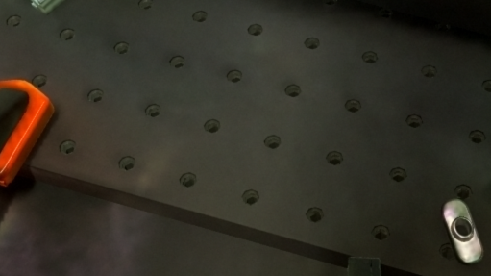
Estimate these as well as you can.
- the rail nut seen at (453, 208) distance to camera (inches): 11
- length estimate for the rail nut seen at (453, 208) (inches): 1
